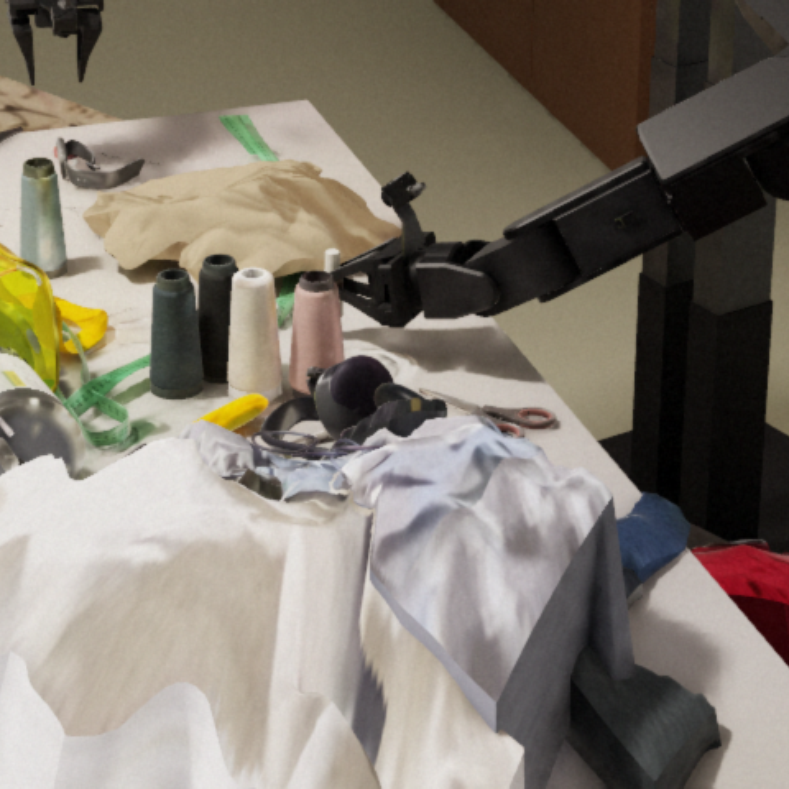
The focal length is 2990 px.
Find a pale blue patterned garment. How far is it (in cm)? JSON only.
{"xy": [466, 566], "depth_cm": 223.5}
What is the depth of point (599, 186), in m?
2.77
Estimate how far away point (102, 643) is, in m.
2.11
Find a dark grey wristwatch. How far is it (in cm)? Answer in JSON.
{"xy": [110, 179], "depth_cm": 329.8}
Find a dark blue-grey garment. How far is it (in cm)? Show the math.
Position in the image: (643, 712)
Edge pixels: (570, 706), (702, 756)
Size in the image = sqrt((702 - 570)^2 + (756 - 706)^2) = 141 px
Physical size ≈ 10.6 cm
Depth = focal length * physical size / size in the image = 2990 * 10.6 / 141 = 224.8 cm
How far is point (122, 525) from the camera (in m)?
2.28
